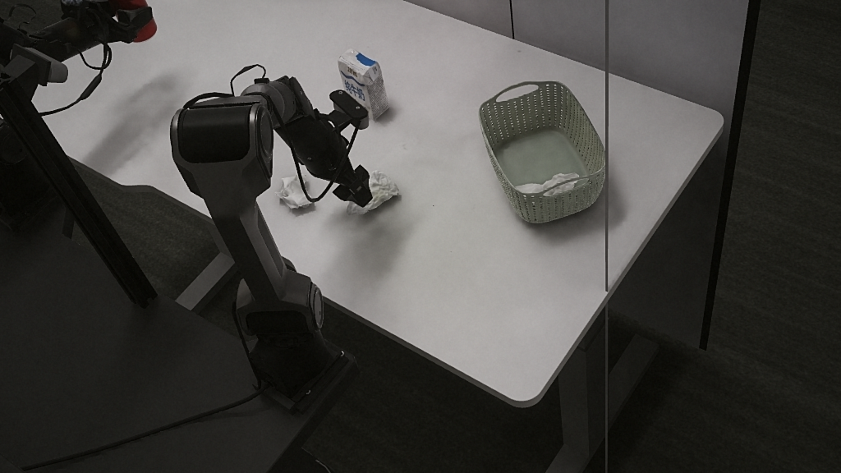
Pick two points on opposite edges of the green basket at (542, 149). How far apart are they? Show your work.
True size ≈ 16.0 cm
Edges: (494, 170), (593, 127)
Apparent size = √((593 - 494)² + (170 - 127)²) = 108 px
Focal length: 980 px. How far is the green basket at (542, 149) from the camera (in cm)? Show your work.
Distance from the camera = focal length × true size / apparent size = 980 × 16.0 / 108 = 145.2 cm
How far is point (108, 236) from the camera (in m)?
1.34
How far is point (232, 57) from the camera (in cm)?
179.1
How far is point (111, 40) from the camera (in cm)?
160.2
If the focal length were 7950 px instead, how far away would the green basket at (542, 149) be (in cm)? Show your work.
Distance from the camera = focal length × true size / apparent size = 7950 × 16.0 / 108 = 1177.8 cm
